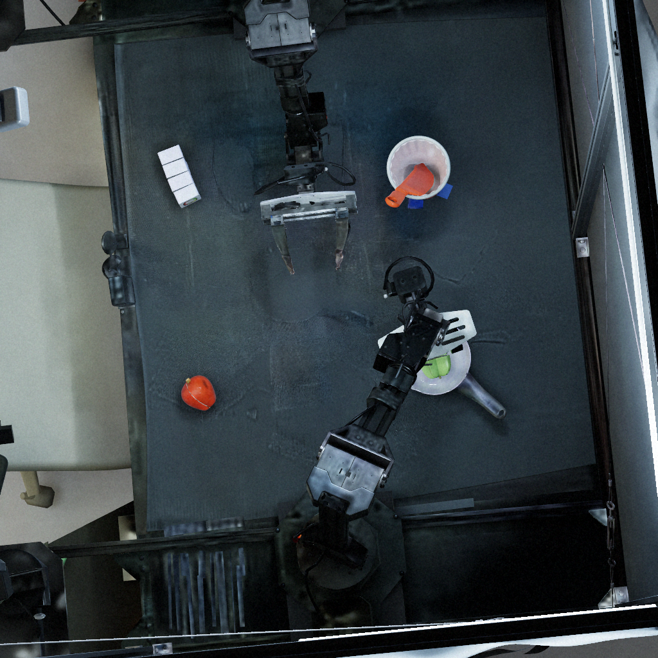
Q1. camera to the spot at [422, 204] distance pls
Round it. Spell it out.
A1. three hundred fifty-nine centimetres

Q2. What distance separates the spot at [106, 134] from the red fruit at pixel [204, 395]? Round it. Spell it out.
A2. forty-seven centimetres

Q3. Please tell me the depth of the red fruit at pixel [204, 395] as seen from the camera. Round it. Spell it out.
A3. three hundred fifty-three centimetres

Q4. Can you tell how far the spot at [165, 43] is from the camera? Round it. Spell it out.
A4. three hundred sixty-six centimetres

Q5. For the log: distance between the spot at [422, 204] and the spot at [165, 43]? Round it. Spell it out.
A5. fifty-one centimetres

